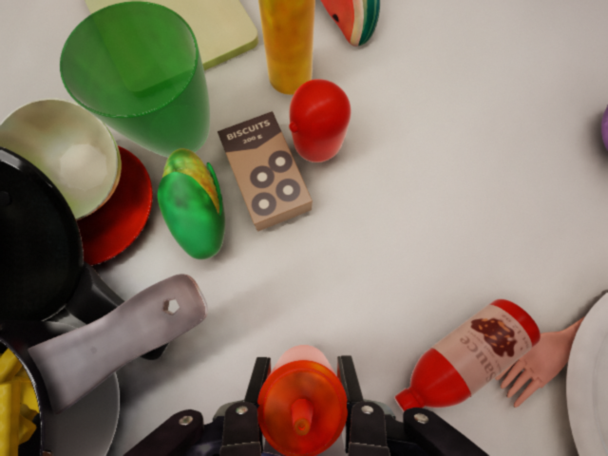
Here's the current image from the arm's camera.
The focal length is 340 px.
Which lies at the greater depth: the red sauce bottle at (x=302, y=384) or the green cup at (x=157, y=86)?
The green cup.
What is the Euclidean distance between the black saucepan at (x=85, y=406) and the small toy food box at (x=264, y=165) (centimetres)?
17.2 cm.
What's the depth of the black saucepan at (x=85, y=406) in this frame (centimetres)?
17.5 cm.
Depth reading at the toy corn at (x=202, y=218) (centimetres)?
21.2 cm.
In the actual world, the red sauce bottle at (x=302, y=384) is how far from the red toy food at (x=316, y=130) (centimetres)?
14.5 cm.
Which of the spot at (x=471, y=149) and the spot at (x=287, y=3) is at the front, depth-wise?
The spot at (x=287, y=3).
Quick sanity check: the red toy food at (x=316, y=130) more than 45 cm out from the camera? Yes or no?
No.
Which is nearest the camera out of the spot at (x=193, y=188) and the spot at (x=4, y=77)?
The spot at (x=193, y=188).
